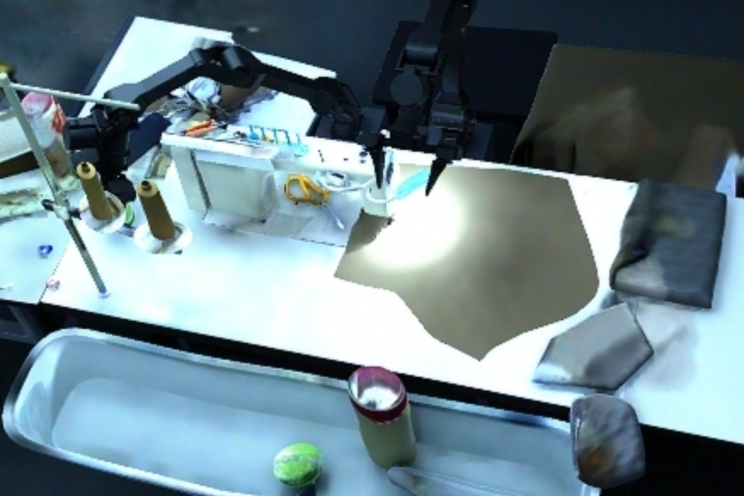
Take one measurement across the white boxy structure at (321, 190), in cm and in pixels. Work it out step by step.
Physical size ≈ 47.8 cm
Edges: (177, 169), (400, 202)
Size in pixels = sqrt((400 - 177)^2 + (202 - 169)^2) = 225 px
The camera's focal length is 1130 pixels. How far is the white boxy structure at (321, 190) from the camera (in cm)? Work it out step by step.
Depth = focal length * physical size / size in pixels = 1130 * 47.8 / 225 = 240.1 cm
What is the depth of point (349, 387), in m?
1.987
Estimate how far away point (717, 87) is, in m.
2.701
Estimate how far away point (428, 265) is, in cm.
230.4
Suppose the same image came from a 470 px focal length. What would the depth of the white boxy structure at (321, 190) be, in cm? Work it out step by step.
Depth = focal length * physical size / size in pixels = 470 * 47.8 / 225 = 99.8 cm
